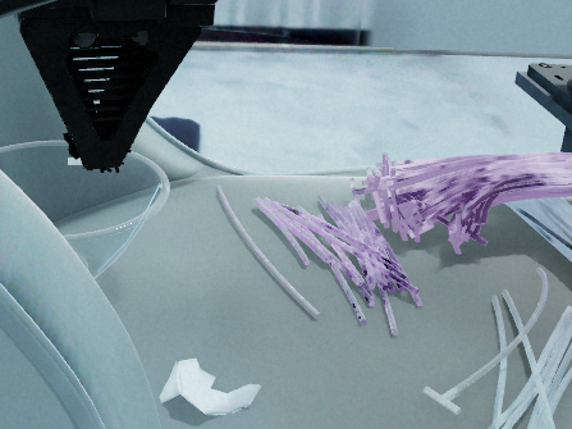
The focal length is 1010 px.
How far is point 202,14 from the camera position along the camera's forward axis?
1.195 ft

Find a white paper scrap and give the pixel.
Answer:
(186,382)

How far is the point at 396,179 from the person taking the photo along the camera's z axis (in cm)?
57.7

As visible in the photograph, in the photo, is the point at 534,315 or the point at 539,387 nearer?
the point at 539,387

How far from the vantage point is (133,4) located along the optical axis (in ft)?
1.131

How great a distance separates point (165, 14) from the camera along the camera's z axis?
352mm

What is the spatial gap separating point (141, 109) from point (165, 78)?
0.018 metres

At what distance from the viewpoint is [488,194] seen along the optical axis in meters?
0.556

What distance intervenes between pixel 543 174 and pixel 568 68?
403mm

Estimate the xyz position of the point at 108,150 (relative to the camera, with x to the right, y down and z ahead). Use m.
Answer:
(-0.073, -0.026, 0.414)

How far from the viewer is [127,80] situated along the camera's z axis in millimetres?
405

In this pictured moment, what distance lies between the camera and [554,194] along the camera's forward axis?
578 millimetres

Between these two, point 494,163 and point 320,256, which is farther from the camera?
point 494,163

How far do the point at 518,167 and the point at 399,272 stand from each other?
0.118 metres

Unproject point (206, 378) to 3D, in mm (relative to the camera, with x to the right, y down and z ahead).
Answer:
(-34, 70, 429)

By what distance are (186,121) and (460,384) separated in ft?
5.613

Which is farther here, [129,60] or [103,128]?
[103,128]

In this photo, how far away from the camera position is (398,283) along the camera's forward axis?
514 millimetres
